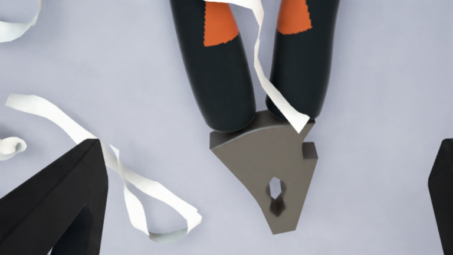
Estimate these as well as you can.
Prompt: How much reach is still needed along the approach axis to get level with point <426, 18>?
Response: Looks like 69 millimetres.

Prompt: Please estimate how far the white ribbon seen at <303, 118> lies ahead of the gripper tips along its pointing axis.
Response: Still 48 millimetres.

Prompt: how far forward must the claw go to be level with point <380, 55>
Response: Still 69 millimetres.

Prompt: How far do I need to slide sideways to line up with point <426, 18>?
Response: Around 58 millimetres to the right.

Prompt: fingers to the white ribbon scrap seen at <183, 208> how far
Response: 116 millimetres in a straight line.

